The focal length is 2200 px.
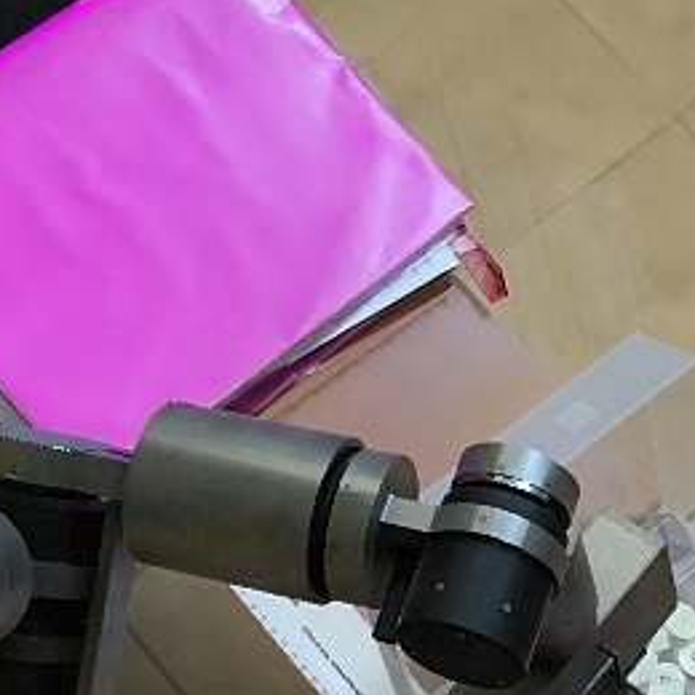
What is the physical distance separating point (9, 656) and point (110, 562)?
72 millimetres

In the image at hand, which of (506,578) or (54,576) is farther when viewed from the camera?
(54,576)

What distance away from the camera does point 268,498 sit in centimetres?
108.8

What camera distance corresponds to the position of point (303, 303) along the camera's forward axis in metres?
1.433

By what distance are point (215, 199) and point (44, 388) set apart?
0.166 meters

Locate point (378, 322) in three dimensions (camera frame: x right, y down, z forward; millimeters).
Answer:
(20, -17, 1454)

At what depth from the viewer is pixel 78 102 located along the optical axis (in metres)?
1.436

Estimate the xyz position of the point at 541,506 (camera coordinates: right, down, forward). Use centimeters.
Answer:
(9.4, 7.7, 108.3)

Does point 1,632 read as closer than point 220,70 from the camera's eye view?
Yes

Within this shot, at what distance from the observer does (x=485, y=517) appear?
1.064 m

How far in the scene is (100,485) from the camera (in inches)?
44.72

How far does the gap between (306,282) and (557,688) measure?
0.348m

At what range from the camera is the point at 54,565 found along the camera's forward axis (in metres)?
1.140

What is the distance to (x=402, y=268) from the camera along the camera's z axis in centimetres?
146.9

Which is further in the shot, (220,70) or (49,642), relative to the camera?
(220,70)

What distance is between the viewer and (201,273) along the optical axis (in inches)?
55.77

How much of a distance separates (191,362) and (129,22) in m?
0.236
